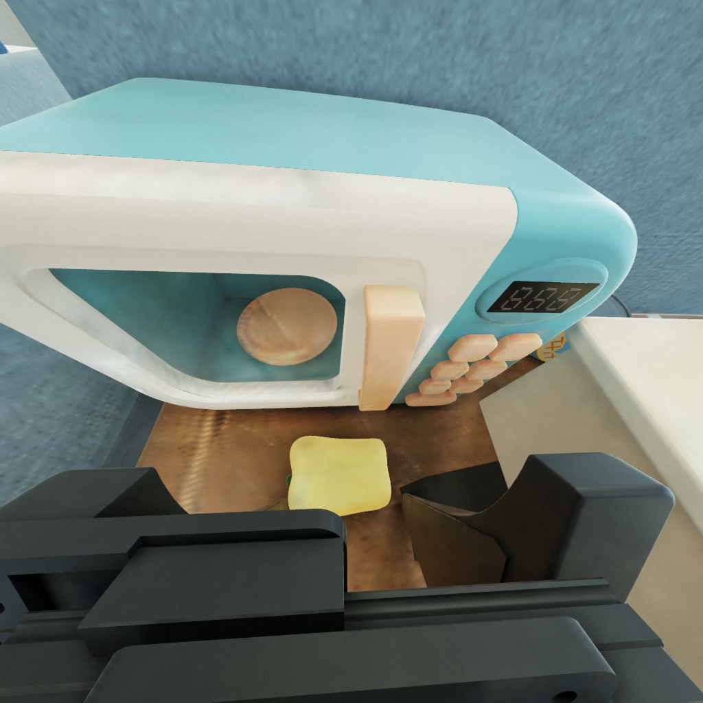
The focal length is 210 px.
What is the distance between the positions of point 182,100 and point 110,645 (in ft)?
0.434

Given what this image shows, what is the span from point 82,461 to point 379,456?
20.0cm

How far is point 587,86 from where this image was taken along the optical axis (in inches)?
4.29

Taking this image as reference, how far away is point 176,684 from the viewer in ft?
0.063

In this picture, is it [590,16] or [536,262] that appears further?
[590,16]

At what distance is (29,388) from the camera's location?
0.129m

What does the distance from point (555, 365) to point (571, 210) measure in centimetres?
9.5

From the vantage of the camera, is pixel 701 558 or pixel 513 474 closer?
pixel 701 558

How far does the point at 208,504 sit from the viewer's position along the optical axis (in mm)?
136

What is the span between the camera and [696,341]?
97mm

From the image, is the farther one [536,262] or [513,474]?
[513,474]

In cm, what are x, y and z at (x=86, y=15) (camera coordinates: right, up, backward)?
(-10.9, 13.8, -8.8)

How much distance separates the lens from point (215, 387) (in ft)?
0.458

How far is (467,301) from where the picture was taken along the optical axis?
0.075 m

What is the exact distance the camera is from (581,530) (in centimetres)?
4.1

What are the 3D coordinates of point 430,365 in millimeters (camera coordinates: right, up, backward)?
(43, -8, -116)

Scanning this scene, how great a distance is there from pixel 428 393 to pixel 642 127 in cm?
19.5
